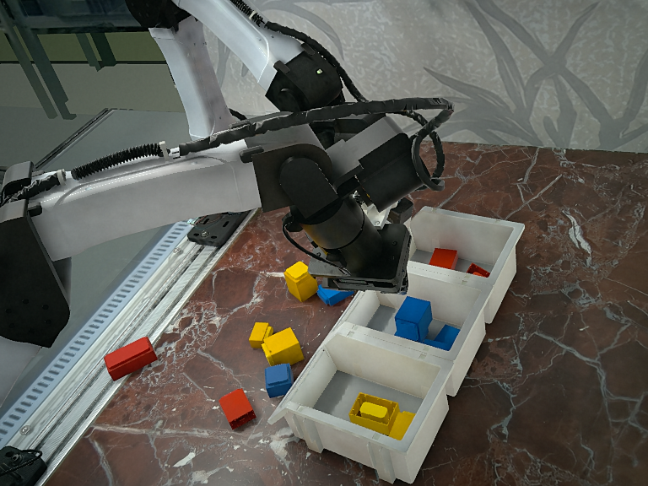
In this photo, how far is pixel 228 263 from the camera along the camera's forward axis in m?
1.009

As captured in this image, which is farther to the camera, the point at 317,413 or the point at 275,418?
the point at 275,418

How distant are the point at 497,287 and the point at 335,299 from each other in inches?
8.69

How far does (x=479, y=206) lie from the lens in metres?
0.997

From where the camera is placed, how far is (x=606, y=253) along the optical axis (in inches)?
34.14

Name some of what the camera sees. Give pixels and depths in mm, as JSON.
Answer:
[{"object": "red toy brick", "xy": [230, 407], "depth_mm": 769}, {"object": "blue toy brick", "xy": [416, 311], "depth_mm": 782}, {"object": "yellow toy brick", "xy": [287, 342], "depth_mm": 810}]

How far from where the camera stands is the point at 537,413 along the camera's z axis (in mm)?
702

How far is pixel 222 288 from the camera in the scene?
0.966 m

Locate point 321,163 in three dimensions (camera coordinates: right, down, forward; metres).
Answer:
(-0.003, -0.068, 0.543)

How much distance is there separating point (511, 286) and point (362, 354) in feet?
0.804

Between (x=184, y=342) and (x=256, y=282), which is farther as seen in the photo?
(x=256, y=282)

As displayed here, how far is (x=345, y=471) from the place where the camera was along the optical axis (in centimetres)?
69.4

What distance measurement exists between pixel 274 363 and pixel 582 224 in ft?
1.582

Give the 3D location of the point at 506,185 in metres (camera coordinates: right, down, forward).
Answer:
(0.293, -0.093, 1.025)

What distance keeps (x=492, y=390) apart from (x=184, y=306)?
0.460m

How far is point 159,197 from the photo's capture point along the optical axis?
1.724 feet

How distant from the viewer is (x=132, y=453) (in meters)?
0.765

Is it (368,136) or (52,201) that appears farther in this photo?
(368,136)
